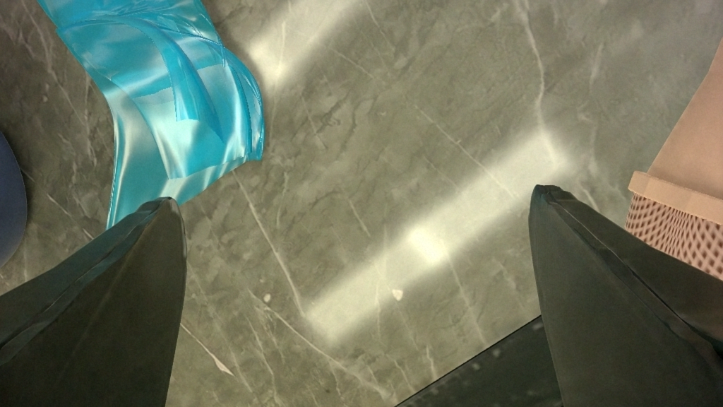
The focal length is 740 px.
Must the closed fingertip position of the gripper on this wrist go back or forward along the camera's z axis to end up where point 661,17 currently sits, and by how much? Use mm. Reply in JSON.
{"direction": "forward", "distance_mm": 280}

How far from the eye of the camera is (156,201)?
0.138m

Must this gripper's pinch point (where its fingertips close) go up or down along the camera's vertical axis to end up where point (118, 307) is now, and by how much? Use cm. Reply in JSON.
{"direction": "down", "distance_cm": 2.1}

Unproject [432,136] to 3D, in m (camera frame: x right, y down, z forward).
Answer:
(0.047, -0.044, 0.487)

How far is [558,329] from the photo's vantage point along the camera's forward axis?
0.128m

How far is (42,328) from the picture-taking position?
0.289ft

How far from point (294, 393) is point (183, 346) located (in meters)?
0.103

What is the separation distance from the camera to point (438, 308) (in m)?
0.539

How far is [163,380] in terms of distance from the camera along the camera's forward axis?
0.133 m

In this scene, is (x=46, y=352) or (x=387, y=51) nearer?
(x=46, y=352)

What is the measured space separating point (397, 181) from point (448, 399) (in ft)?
0.593

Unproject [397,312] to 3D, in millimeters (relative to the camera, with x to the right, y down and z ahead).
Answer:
(27, 82, 551)

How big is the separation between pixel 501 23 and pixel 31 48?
34.7 cm

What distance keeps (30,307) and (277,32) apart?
1.358ft

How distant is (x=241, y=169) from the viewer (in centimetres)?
53.9

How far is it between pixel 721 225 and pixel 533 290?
0.351m

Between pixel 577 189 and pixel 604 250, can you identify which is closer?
pixel 604 250

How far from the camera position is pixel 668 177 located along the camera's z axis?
180 mm

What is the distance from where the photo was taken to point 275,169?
53.1 centimetres

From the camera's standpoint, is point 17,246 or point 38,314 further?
point 17,246

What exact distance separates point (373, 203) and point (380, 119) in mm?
62

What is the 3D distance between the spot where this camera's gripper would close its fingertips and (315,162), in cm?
38.3

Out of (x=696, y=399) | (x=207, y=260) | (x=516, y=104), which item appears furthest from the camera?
(x=207, y=260)

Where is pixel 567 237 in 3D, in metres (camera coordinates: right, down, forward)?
(0.034, 0.006, 0.120)

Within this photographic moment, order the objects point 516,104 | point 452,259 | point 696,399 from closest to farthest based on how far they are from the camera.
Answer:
point 696,399 → point 516,104 → point 452,259

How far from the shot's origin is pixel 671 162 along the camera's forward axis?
18.1cm

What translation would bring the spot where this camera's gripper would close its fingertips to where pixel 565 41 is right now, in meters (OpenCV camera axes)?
(0.123, -0.091, 0.300)
